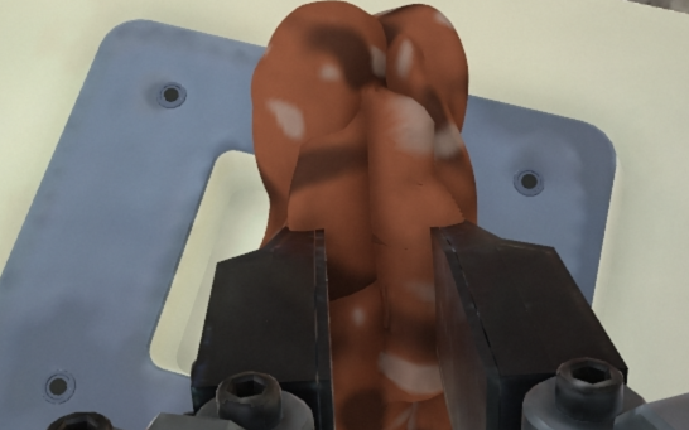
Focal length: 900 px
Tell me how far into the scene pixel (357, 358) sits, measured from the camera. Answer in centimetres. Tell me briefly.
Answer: Pixel (357, 358) lies at roughly 12.2 cm from the camera.
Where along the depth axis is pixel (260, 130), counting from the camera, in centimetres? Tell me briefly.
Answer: The distance from the camera to pixel (260, 130) is 12.3 cm.
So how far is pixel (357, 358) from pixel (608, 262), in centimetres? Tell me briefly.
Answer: The actual distance between pixel (357, 358) and pixel (608, 262) is close to 9.8 cm.
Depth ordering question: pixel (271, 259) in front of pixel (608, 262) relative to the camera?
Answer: Yes
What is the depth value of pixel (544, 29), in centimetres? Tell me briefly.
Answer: From the viewpoint of this photo, pixel (544, 29) is 22.9 cm away.
